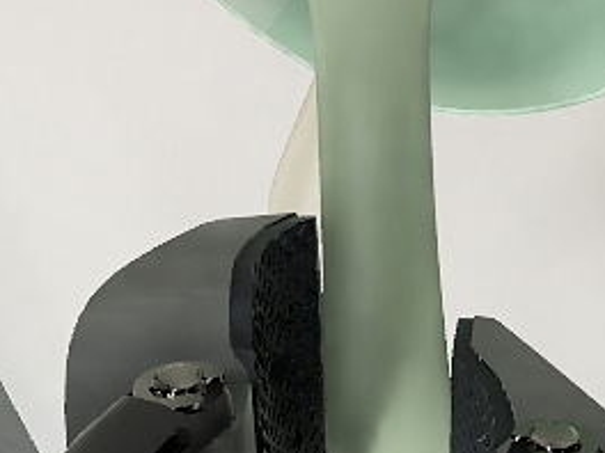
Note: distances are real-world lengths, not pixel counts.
Between the spot at pixel 136,319 and the spot at pixel 12,149, how far is it?
around 35 centimeters
What's the camera's distance to the spot at pixel 239,419?
around 10 centimeters
The spot at pixel 12,149 is how far from the camera?
around 44 centimeters
For this image, is the spot at pixel 493,374 less than 7 centimeters away from the camera?
no
